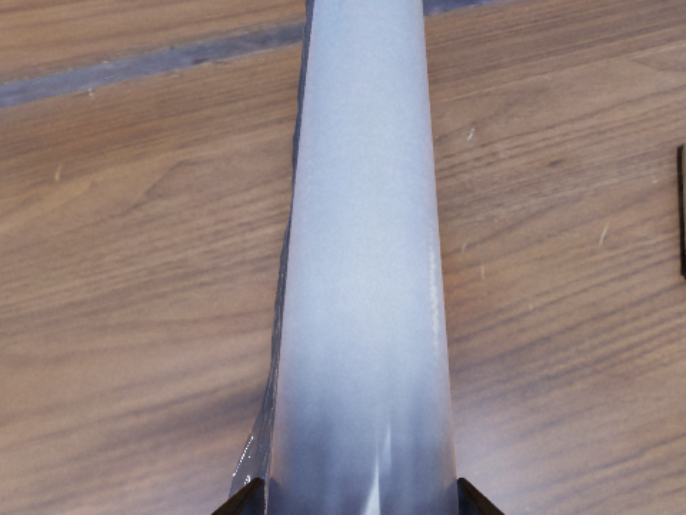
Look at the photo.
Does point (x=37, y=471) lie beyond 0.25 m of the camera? No.
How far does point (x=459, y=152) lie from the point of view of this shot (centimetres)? Its depth is about 23.6 cm.
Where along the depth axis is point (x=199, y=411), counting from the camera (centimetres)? Maybe 18.9 cm.
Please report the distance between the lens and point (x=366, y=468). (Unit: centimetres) Estimated at 8.7 cm.
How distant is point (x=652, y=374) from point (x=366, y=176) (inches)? I get 6.7 in.
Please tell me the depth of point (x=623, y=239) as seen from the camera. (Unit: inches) Its depth is about 8.4 in.
